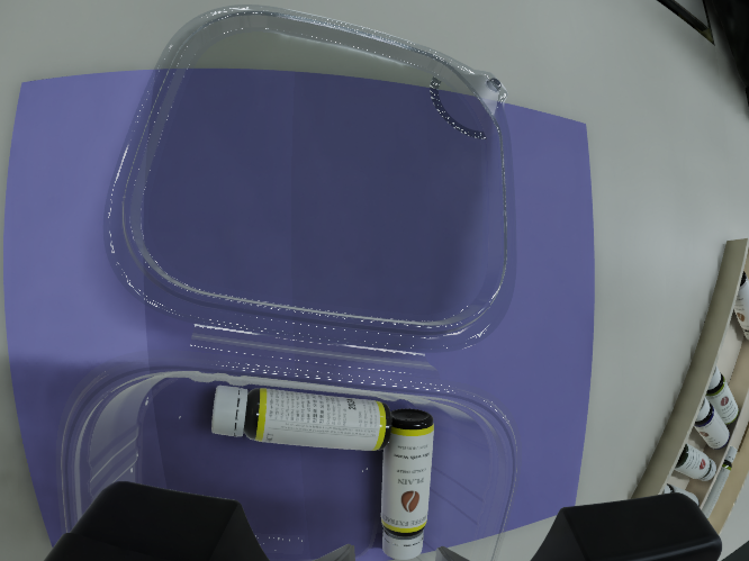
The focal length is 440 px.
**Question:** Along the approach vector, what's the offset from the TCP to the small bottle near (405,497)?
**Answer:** around 51 millimeters

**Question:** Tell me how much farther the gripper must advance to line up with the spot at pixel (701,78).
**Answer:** around 255 millimeters

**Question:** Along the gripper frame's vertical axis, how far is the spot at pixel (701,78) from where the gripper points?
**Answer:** up: 235 millimeters

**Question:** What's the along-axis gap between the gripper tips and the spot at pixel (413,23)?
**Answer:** around 144 millimeters

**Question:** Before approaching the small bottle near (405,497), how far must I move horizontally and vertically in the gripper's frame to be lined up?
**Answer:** right: 4 millimeters; down: 19 millimeters

